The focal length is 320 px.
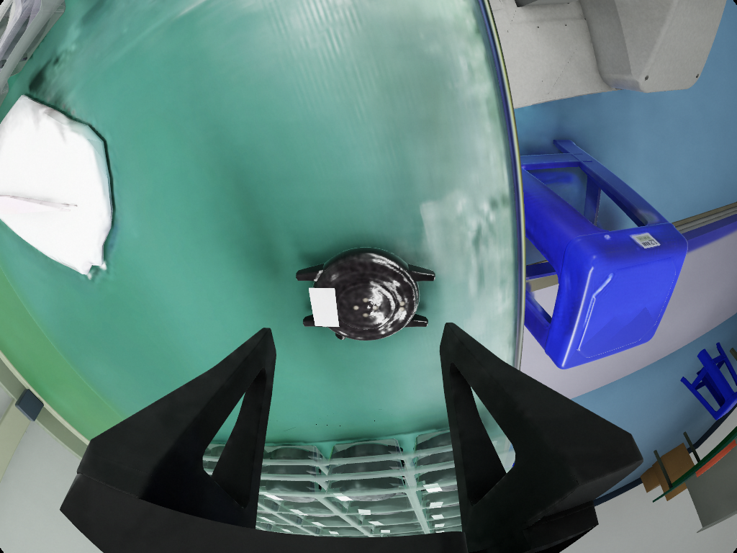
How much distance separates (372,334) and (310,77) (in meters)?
0.10

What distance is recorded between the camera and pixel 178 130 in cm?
9.6

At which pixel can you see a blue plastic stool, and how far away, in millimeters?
(618, 288), 378 millimeters

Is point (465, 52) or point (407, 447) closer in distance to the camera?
point (465, 52)

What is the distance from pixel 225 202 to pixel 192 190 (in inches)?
0.61

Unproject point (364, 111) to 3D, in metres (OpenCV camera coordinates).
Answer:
(-0.001, -0.056, 0.096)

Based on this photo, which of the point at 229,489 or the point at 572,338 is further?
the point at 572,338

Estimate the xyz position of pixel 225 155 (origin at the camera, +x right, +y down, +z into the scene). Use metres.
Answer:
(-0.053, -0.045, 0.103)

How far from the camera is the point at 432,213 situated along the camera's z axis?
11.7 cm

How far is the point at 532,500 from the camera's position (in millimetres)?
45

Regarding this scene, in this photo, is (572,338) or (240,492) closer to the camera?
(240,492)

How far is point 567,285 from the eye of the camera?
42.1cm

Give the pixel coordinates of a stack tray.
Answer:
(363, 450)

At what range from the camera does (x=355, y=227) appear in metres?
0.12

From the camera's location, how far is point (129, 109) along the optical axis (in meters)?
0.09

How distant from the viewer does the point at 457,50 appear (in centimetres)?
8.4

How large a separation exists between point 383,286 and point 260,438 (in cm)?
7.2

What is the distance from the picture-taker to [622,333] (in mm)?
435

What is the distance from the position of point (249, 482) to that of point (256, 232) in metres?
0.09
